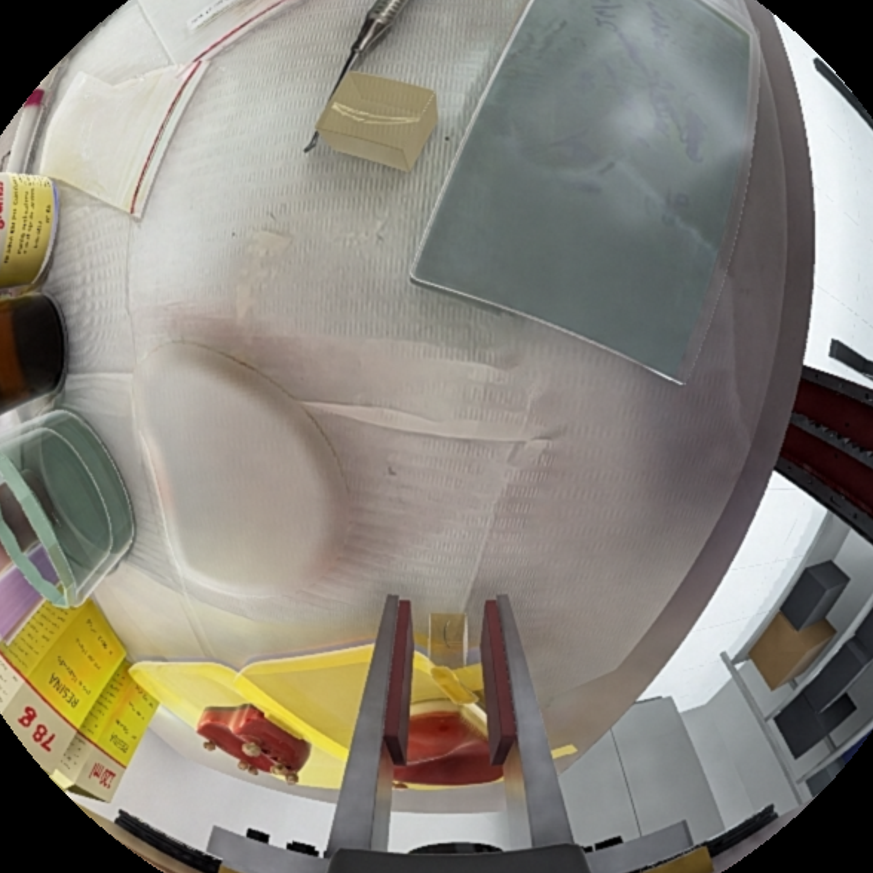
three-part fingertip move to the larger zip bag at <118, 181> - left by 4.0 inches / up by 5.4 inches / forward by 0.5 inches
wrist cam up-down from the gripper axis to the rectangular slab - up by 5.3 inches
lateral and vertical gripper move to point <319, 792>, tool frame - left by 5.3 inches / down by 14.3 inches
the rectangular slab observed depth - 2.3 inches
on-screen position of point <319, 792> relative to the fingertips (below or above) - below
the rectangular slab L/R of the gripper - right
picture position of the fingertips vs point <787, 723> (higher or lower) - higher
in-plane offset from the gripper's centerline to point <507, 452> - right by 0.6 inches / up by 2.0 inches
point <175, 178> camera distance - 2.6 inches
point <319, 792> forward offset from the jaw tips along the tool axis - 0.6 inches
